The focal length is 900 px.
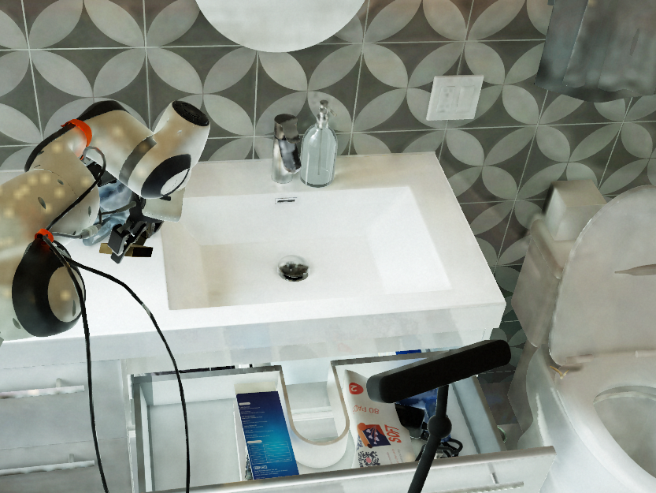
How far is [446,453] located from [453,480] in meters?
0.19

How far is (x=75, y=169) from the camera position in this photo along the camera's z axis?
123.4 cm

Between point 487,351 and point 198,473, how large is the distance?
2.887ft

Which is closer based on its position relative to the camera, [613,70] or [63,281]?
[63,281]

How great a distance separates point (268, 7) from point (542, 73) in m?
0.60

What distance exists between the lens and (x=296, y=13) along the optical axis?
5.883 ft

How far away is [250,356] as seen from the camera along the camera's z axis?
1752 millimetres

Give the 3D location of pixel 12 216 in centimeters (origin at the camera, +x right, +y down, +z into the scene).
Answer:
(-39.4, -3.7, 111.5)

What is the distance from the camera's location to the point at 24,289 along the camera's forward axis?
105.7cm

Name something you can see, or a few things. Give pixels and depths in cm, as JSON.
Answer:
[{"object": "clear soap dispenser", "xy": [316, 140], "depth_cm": 189.8}, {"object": "long blue carton", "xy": [276, 445], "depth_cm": 169.5}]

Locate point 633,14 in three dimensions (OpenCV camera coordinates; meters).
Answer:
(0.627, -0.475, 1.869)

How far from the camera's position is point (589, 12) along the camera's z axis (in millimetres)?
1840

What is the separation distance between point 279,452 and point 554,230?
0.96 metres

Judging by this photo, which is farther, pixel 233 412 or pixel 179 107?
pixel 233 412

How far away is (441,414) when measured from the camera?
1.00m

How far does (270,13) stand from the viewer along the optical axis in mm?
1782

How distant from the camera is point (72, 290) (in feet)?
3.58

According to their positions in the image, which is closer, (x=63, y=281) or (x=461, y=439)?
(x=63, y=281)
